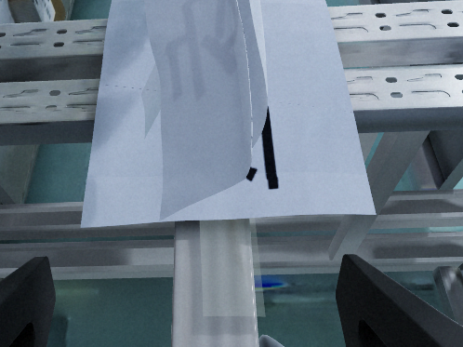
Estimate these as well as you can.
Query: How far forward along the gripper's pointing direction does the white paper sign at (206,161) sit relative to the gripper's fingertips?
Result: 123 millimetres
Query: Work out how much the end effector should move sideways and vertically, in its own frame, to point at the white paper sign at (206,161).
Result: 7 millimetres to the right; 40 millimetres down
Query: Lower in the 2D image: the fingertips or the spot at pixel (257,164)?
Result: the fingertips
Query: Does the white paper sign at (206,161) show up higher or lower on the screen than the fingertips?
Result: higher
